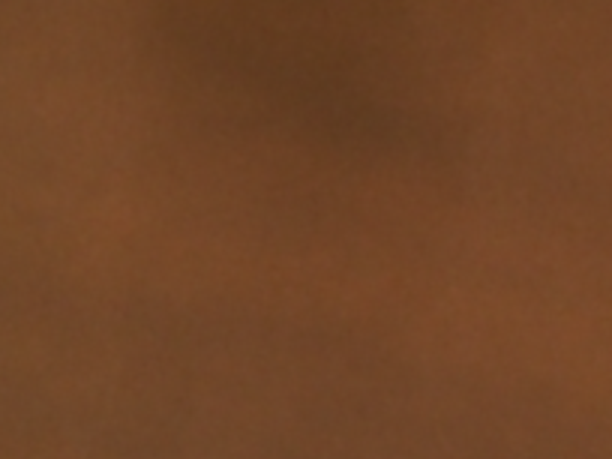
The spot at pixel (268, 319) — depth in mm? Approx. 479 mm
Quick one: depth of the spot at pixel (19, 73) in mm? Approx. 477 mm
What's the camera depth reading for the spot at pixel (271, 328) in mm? Approx. 479 mm
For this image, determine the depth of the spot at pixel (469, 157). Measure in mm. Approx. 459 mm
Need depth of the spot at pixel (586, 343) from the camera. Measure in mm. Approx. 464 mm
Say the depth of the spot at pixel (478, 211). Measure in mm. Approx. 461 mm
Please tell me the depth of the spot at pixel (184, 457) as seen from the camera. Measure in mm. Approx. 492 mm
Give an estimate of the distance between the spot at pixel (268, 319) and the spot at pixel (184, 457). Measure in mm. Approx. 19 mm
